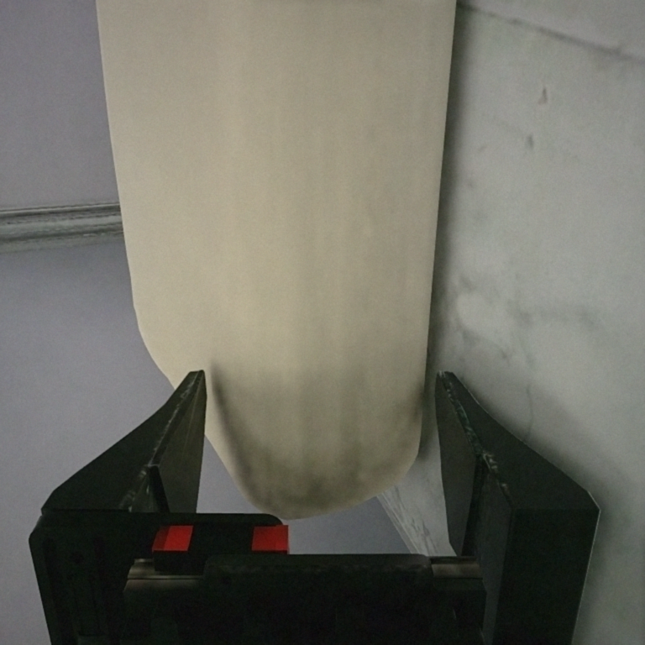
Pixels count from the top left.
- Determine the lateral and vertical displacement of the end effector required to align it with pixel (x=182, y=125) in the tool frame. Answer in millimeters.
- Left 48 mm; up 99 mm
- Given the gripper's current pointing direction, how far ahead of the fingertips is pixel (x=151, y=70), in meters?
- 0.053 m
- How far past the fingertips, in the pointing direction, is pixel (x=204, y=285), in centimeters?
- 0.8 cm
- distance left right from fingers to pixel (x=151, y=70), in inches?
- Left 2.6 in
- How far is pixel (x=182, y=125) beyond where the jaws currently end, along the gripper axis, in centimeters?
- 2.1 cm
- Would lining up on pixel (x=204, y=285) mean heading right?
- No
